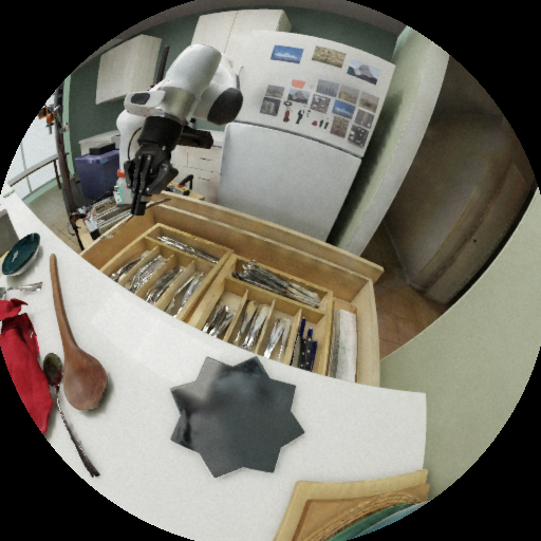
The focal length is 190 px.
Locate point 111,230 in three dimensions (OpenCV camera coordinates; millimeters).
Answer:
(-455, -113, 414)

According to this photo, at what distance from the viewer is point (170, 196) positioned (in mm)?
525

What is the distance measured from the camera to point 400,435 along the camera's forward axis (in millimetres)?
148

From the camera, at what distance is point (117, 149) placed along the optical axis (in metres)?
0.628

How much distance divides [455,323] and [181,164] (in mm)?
1748

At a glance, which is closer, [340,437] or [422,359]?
[340,437]

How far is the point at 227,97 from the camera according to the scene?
275mm

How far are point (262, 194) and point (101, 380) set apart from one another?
1113mm

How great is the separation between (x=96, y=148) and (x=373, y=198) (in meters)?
1.366

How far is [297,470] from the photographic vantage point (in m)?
0.119

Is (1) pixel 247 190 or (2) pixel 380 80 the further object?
(1) pixel 247 190

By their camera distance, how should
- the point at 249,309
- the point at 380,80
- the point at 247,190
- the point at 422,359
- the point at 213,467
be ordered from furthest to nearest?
the point at 247,190
the point at 380,80
the point at 249,309
the point at 422,359
the point at 213,467

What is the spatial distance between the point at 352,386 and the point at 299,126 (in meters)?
1.045

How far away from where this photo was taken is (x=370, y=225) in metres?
0.883

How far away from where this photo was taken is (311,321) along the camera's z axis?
1.601 feet

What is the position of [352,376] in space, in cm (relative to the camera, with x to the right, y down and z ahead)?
(18.3, 23.7, 36.0)

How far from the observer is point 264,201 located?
1.101m
